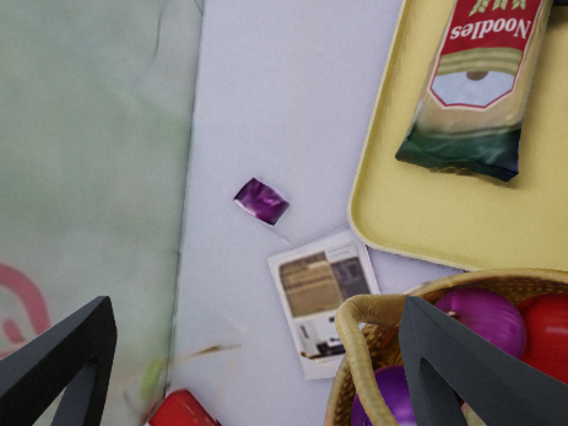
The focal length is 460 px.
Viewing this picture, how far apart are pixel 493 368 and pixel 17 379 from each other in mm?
77

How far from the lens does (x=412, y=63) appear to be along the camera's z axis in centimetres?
47.9

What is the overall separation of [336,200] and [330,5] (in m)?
0.225

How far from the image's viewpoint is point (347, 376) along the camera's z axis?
0.372 m

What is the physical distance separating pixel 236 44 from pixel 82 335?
0.525 meters

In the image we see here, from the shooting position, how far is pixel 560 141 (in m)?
0.420

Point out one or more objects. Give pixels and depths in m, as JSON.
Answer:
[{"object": "purple candy", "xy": [254, 198], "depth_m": 0.505}]

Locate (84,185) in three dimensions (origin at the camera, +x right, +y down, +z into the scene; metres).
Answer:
(-0.167, -0.023, 0.375)

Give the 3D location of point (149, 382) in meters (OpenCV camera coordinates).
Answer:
(-0.143, 0.179, 0.478)

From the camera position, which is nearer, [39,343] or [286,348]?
[39,343]

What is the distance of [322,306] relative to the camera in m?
0.455

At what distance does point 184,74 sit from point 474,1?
31.3 cm

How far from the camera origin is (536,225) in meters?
0.413

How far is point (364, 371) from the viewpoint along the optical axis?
0.187 m

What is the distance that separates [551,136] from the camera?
1.387 ft

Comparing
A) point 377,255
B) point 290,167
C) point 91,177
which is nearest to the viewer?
point 91,177

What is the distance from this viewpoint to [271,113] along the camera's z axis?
0.528 m

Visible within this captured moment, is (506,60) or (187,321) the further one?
(187,321)
